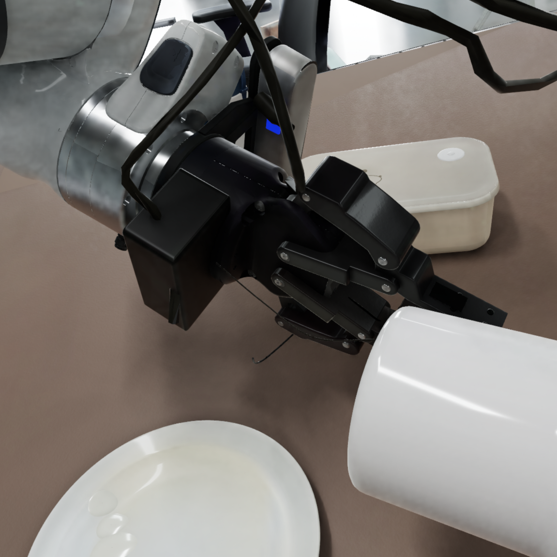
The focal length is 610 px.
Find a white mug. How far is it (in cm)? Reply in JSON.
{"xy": [504, 473], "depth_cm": 21.7}
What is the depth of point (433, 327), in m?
0.253
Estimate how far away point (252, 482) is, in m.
0.402
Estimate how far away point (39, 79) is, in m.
0.343
